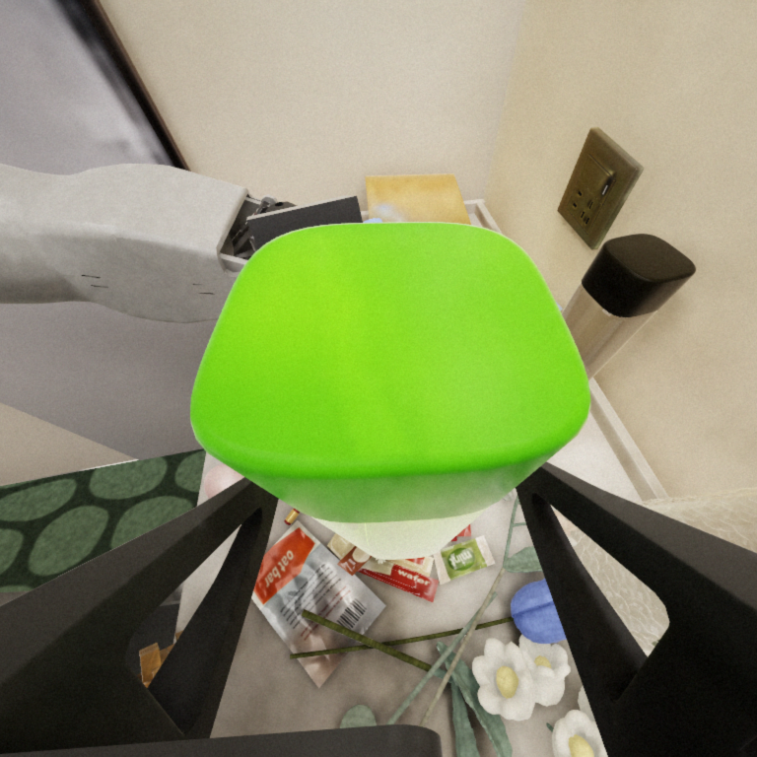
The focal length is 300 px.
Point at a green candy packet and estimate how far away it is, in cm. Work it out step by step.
Location: (453, 564)
Edges: (436, 568), (488, 548)
Apparent span = √((488 − 436)² + (568 − 548)²) = 56 px
Real span ≈ 5.4 cm
Depth = focal length × real span ÷ apparent span = 300 × 5.4 ÷ 56 = 28.9 cm
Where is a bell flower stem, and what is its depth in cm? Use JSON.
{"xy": [527, 557], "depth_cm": 26.8}
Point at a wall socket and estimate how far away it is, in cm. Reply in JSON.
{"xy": [599, 165], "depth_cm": 32.3}
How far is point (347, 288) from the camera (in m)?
0.052
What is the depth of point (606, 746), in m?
0.070
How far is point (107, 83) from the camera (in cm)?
38.5
